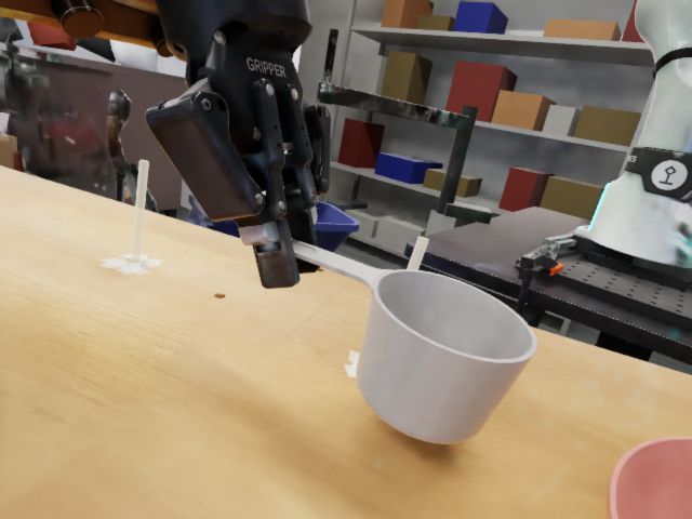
Taking depth into account, what's the distance between the grey measuring cup at <444, 336> and the white stick at <138, 213>? -> 28.7 cm
Is the spot at <453, 167> further back in the scene than the white stick at <138, 213>? Return a boolean. -> True
distance from the spot at <423, 484> to the spot at <18, 177>? -> 67.2 cm
Camera distance of the grey measuring cup at <444, 336>? -> 27.0 cm
Report the depth value at the spot at <423, 484>. -> 22.2 cm
Need depth of the spot at <393, 290> from the camera. -> 25.3 cm
Which of the two, the spot at <563, 444> or the spot at <18, 177>, is further from the camera? -> The spot at <18, 177>
